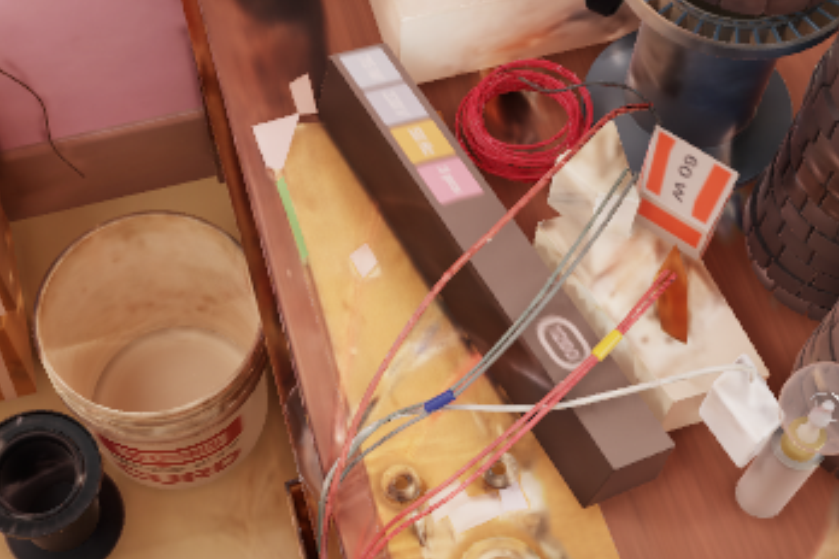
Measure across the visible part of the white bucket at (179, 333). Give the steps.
Actual span ≈ 36.4 cm
Opposite edges: (119, 217), (185, 488)
Span in pixels = sqrt((185 - 119)^2 + (488 - 217)^2) = 279 px
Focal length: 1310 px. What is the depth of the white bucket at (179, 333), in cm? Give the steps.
Distance = focal length * actual span / span in pixels = 1310 * 36.4 / 279 = 170.9 cm
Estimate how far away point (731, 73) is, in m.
0.881
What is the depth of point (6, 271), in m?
1.589
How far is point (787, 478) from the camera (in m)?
0.787
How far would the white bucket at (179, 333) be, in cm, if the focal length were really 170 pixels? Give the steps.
Distance = focal length * actual span / span in pixels = 170 * 36.4 / 279 = 22.2 cm
